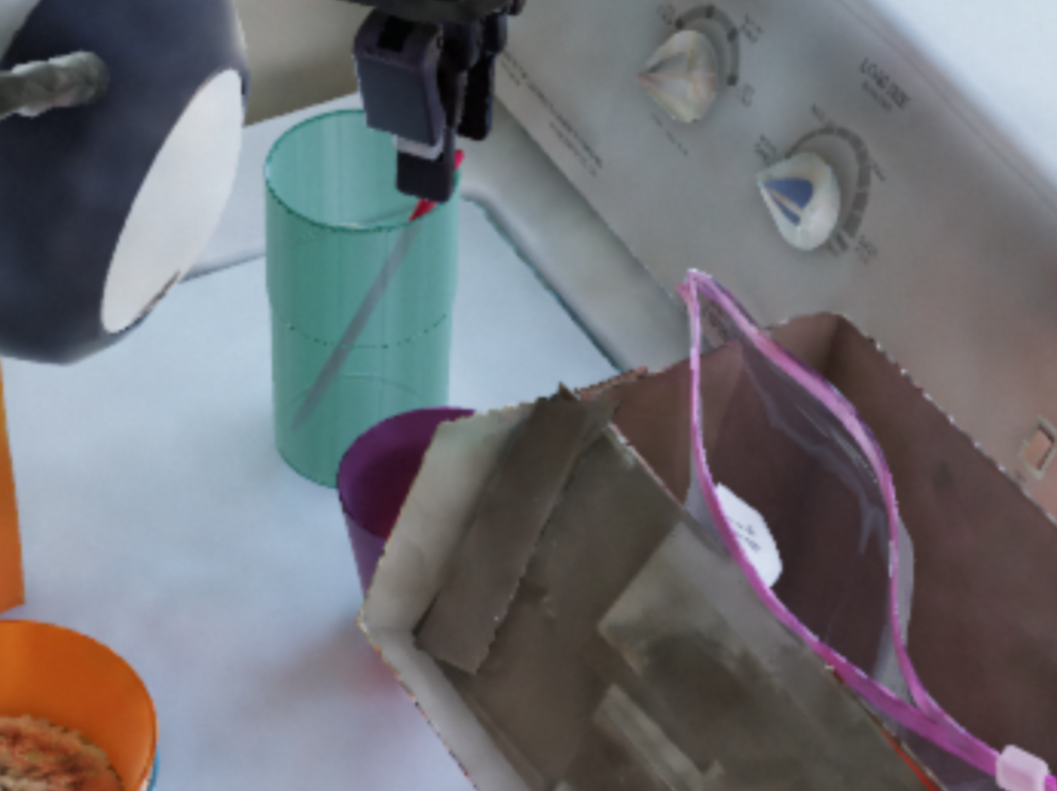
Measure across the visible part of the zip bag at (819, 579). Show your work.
Actual size ~ 5.2 cm
Endpoints: (776, 616), (897, 514)
Size in the image = sqrt((897 - 776)**2 + (616 - 514)**2) = 158 px
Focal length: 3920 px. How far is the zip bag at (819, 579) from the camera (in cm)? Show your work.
Distance from the camera = focal length * actual size / size in the image = 3920 * 5.2 / 158 = 129.0 cm
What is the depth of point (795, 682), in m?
1.24
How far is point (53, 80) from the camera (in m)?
0.83
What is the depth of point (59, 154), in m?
0.87
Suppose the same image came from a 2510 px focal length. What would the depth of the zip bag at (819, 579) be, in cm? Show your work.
Distance from the camera = focal length * actual size / size in the image = 2510 * 5.2 / 158 = 82.6 cm
